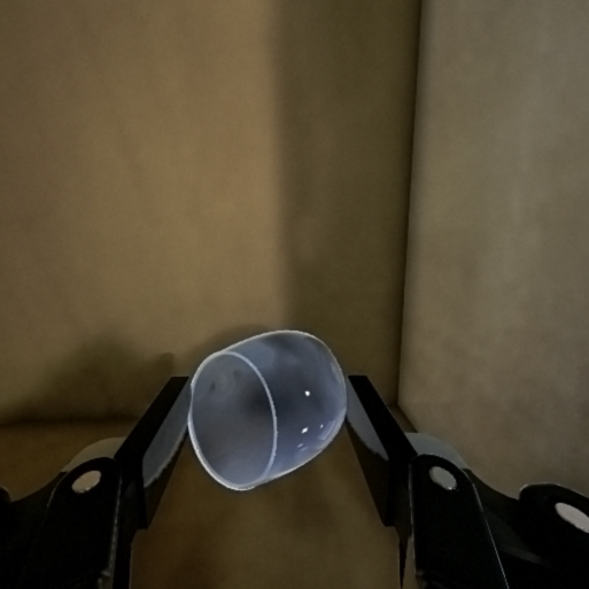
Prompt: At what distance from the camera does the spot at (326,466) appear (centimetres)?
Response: 12.7

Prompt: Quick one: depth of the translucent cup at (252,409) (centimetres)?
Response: 8.3

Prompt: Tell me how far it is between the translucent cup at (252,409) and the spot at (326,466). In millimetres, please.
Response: 67

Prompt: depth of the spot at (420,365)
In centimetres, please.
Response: 14.0

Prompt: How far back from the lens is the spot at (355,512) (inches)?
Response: 4.3

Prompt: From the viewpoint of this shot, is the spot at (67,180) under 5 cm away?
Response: no

